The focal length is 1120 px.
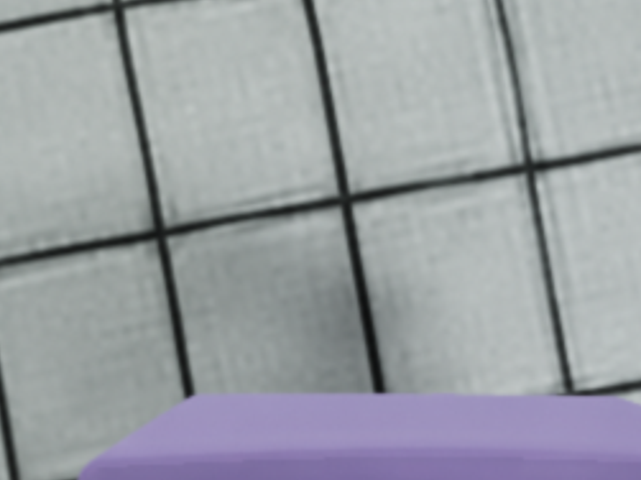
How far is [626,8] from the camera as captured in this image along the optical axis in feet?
0.735

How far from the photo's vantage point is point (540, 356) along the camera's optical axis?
221 mm

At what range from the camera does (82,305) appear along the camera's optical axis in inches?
8.84

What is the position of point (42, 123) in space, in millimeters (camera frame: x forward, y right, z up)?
(227, -55, 23)

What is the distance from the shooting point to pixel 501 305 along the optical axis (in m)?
0.222

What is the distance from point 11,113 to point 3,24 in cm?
1.8

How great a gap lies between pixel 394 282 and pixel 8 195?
0.079 m

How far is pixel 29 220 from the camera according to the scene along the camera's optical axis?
0.226 metres

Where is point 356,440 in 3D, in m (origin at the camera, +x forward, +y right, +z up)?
(0.113, 0.004, -0.021)

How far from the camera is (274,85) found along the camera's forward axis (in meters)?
0.226

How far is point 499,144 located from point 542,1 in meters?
0.030

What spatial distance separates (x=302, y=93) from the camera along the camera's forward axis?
225mm

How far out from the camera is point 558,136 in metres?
0.223

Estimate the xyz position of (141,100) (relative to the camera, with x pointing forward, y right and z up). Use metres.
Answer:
(0.226, -0.036, 0.028)

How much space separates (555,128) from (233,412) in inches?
4.20

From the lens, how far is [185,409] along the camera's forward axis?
0.149 m
